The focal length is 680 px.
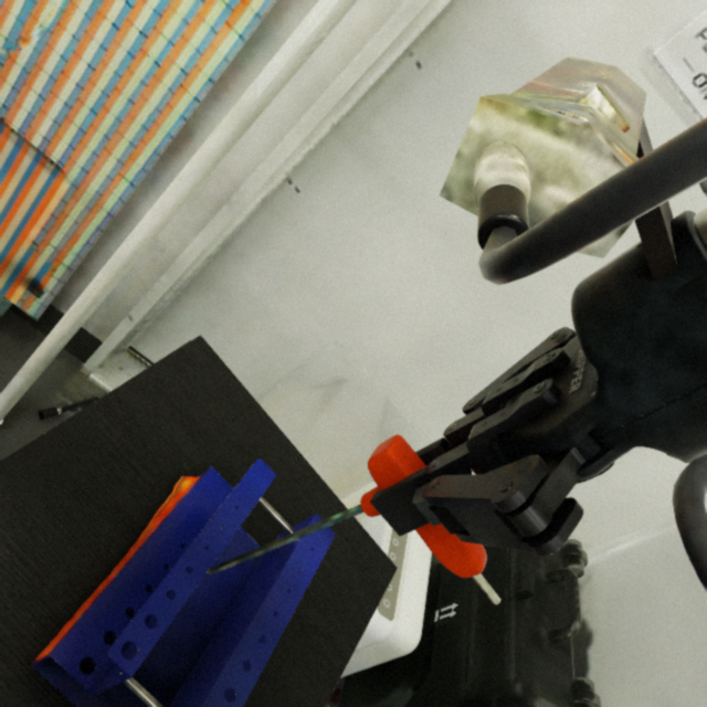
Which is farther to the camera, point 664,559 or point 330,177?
point 664,559

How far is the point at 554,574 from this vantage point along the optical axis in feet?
5.042

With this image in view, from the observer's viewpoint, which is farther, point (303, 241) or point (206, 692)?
point (303, 241)

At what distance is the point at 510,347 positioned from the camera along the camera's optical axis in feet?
5.176

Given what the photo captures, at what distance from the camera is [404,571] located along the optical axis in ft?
4.821

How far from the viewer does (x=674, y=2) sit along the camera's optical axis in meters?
1.097

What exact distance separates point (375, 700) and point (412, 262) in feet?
3.366

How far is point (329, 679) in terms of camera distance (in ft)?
1.872

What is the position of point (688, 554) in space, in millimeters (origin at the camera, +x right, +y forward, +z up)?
(55, 110, -33)

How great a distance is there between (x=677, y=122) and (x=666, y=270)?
117.7 centimetres

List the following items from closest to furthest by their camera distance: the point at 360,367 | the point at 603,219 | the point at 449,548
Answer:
the point at 603,219, the point at 449,548, the point at 360,367

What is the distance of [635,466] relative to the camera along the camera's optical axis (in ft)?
5.137

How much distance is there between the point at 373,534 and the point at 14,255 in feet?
3.196

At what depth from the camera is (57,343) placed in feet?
3.943

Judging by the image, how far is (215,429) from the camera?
24.69 inches

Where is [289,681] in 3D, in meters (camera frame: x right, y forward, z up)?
(-0.051, 0.545, -0.264)

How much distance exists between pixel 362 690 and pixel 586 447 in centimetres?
162.5

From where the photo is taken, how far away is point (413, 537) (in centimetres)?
158.6

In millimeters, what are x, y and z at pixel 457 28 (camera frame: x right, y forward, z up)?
(183, 1183, 570)

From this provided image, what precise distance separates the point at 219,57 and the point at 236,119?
221 millimetres

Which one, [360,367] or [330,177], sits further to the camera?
[360,367]

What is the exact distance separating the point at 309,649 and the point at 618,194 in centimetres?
56.9

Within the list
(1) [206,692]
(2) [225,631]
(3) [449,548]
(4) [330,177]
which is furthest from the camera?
(4) [330,177]
